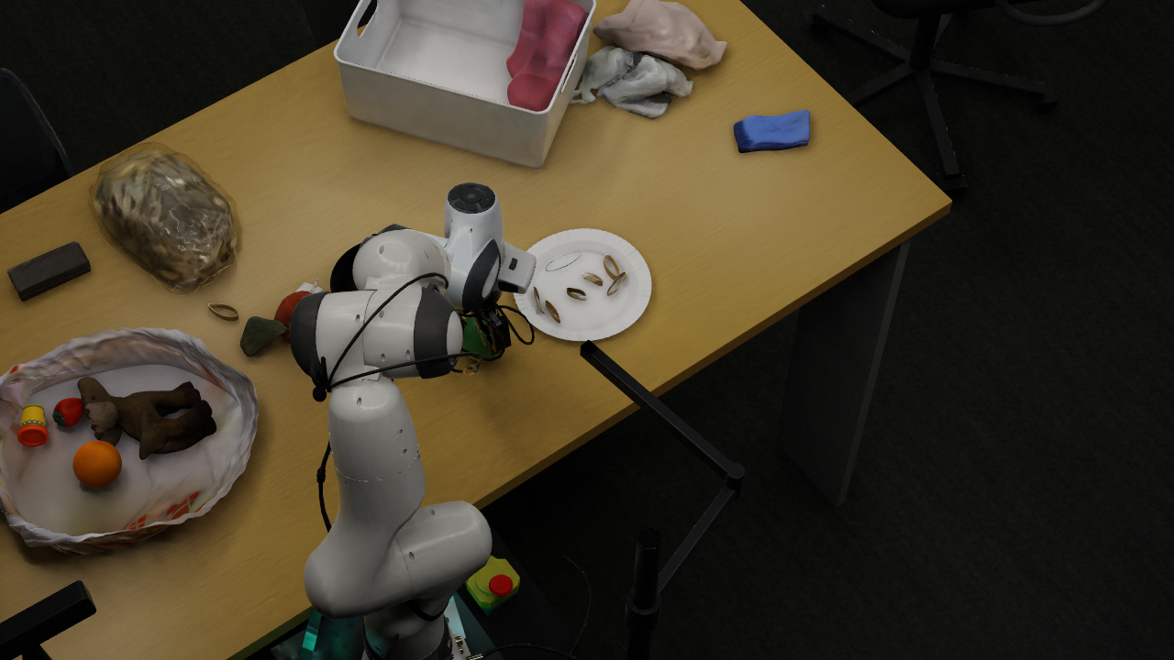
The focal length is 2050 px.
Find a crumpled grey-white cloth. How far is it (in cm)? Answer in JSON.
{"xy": [629, 82], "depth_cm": 354.4}
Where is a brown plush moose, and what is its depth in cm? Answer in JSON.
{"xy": [96, 402], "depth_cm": 314.9}
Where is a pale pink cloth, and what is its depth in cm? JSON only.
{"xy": [639, 30], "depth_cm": 355.7}
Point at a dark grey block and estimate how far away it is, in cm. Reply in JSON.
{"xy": [69, 267], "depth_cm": 331.6}
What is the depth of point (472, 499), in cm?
312.2
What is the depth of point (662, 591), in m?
2.76
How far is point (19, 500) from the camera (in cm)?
309.1
